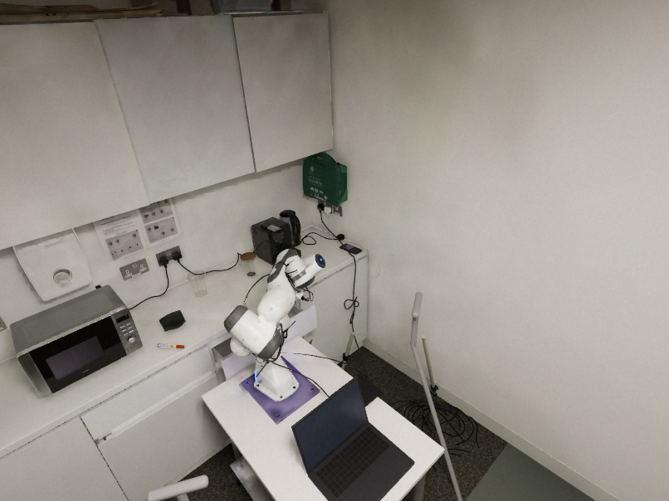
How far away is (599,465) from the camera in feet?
6.263

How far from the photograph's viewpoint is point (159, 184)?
164.4 cm

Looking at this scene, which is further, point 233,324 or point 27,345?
point 27,345

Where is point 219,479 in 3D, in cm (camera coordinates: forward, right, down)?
(203.5, -68.4, 131.4)

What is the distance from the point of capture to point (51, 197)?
1.347 meters

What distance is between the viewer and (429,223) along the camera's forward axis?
6.813 feet

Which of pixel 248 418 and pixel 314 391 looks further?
pixel 314 391

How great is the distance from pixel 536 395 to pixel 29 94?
8.548ft

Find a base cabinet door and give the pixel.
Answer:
(69,489)

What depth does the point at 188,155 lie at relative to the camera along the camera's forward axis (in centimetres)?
169.8

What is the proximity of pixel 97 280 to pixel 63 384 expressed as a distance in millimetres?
568

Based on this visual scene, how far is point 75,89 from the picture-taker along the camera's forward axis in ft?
4.268

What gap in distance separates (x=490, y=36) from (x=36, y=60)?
5.574 ft

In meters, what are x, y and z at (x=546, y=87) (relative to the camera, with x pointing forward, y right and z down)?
(1.476, 0.767, -0.607)

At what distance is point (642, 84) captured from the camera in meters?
1.297

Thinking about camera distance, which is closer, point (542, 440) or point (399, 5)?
point (399, 5)

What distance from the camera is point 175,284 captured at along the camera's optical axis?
217.3 cm

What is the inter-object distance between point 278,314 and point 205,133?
40.27 inches

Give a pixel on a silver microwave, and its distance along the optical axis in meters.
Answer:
[104, 319], 1.514 meters
